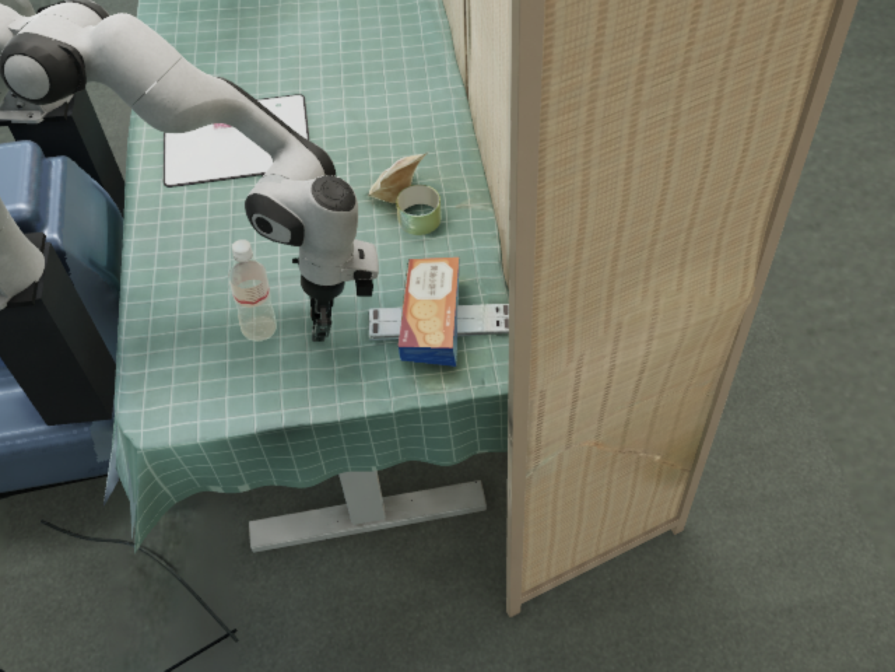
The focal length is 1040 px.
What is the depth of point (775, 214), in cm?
155.5
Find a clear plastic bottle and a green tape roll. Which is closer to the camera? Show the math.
Clear plastic bottle: at (255, 300), depth ~ 177.8 cm
Green tape roll: at (417, 196), depth ~ 203.8 cm
Compare the depths: 177.8 < 203.8
Closer to the camera: clear plastic bottle
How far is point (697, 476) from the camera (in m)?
2.23
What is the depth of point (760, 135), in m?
1.40
